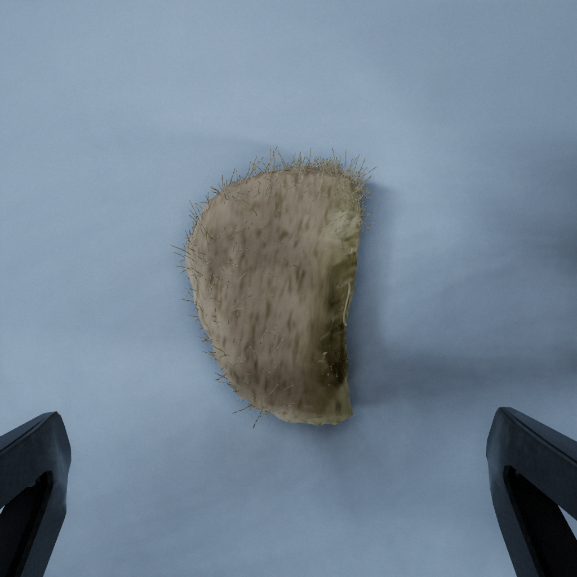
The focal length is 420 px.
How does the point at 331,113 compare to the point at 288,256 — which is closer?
the point at 288,256

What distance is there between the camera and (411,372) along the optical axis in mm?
162

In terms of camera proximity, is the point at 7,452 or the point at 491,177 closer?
the point at 7,452

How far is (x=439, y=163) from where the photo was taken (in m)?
0.174

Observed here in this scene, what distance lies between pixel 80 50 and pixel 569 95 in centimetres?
20.9

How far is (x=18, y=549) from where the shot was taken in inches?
3.09

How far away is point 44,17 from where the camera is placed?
0.596ft

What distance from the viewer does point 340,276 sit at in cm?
14.4

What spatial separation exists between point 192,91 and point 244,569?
188mm

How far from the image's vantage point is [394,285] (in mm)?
167

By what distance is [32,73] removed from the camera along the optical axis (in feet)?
0.584

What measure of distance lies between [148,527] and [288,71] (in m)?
0.188

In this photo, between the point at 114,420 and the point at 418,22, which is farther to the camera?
the point at 418,22

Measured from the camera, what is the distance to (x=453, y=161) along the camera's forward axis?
174mm

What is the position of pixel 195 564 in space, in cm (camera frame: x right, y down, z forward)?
(-3.4, 9.9, 15.2)

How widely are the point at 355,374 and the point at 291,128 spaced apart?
103mm

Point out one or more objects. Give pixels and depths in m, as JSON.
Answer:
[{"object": "brown hairy half-round chunk", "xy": [292, 282], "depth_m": 0.136}]

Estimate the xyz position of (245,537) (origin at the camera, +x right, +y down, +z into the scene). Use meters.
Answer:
(-0.016, 0.090, 0.153)
